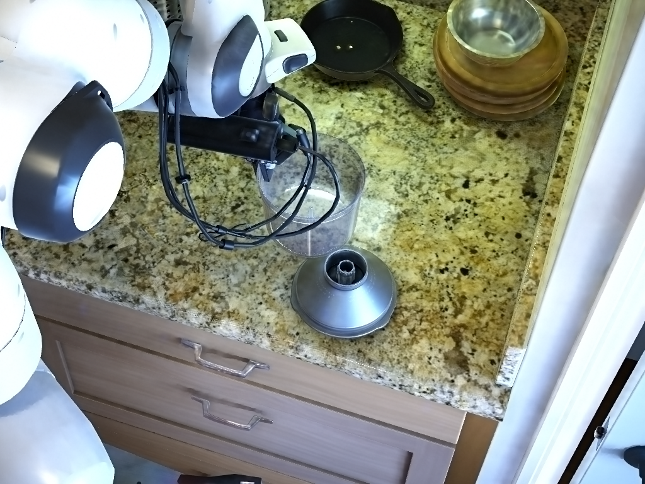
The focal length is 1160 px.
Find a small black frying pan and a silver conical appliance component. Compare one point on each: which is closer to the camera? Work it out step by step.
Small black frying pan: at (378, 34), depth ≈ 178.8 cm
Silver conical appliance component: at (344, 301), depth ≈ 145.7 cm
Depths: 145.7 < 178.8
Answer: silver conical appliance component
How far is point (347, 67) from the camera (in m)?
1.75
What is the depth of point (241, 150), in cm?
127.4
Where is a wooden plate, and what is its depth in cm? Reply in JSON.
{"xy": [518, 106], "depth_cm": 167.4}
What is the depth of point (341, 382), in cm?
156.6
